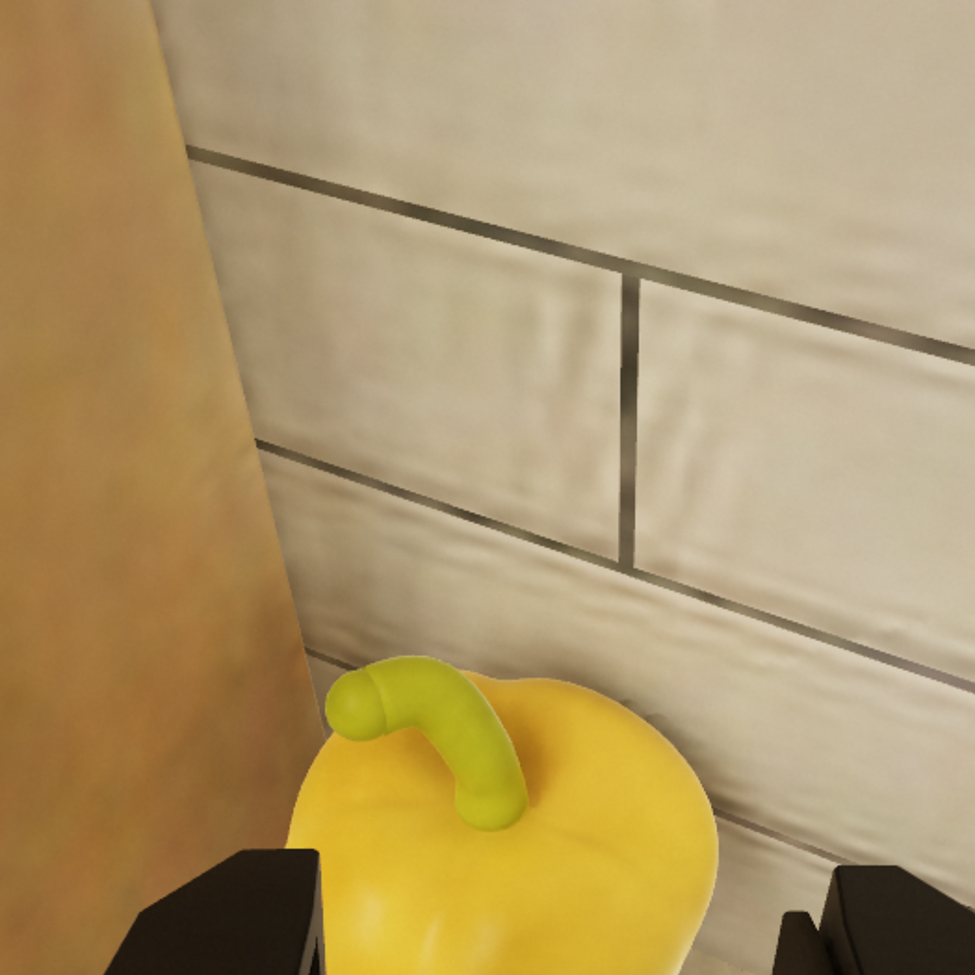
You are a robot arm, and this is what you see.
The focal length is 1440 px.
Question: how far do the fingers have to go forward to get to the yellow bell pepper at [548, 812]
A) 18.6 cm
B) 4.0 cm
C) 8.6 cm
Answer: B

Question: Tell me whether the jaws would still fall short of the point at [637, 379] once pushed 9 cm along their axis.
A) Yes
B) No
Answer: B

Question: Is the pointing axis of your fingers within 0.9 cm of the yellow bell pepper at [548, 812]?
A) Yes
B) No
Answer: B

